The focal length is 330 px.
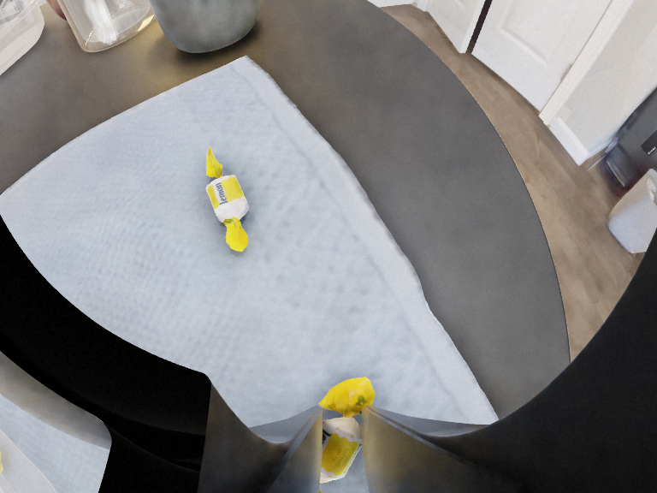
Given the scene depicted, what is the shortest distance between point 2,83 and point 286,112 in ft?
1.286

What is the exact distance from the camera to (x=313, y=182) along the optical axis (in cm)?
15.9

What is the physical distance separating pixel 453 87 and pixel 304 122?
11.0 cm

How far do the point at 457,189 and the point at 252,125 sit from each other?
4.64 inches

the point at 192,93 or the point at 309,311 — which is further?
the point at 192,93

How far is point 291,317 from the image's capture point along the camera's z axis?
0.135 metres

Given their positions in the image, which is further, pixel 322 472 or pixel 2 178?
pixel 2 178

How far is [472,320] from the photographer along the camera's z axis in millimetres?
139

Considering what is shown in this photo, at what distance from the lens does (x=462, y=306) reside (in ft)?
0.463

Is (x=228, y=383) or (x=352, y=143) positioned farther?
(x=352, y=143)

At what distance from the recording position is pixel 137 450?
0.044ft

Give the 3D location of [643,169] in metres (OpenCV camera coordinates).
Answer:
(1.329, -0.323, 0.904)

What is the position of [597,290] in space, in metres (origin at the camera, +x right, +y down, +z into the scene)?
(1.005, 0.164, 0.932)

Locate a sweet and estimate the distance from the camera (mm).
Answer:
(349, 404), 102 mm

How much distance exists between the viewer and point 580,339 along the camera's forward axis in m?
0.866

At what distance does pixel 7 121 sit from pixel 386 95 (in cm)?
34.8

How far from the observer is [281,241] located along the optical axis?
147 millimetres

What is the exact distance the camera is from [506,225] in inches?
6.21
